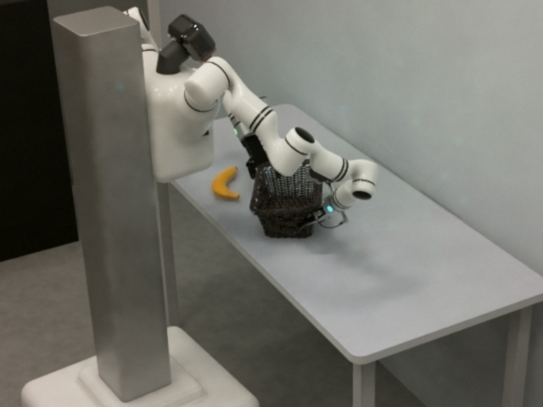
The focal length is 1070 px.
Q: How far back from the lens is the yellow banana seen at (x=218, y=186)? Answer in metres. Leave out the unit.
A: 3.15
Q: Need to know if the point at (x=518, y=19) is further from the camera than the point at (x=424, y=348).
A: no
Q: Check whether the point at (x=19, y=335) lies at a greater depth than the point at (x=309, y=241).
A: yes
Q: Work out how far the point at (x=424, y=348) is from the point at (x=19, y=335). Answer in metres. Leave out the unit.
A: 1.48
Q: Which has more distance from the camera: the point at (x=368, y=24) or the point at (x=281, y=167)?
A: point at (x=368, y=24)
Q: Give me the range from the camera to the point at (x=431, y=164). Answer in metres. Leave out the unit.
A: 3.07
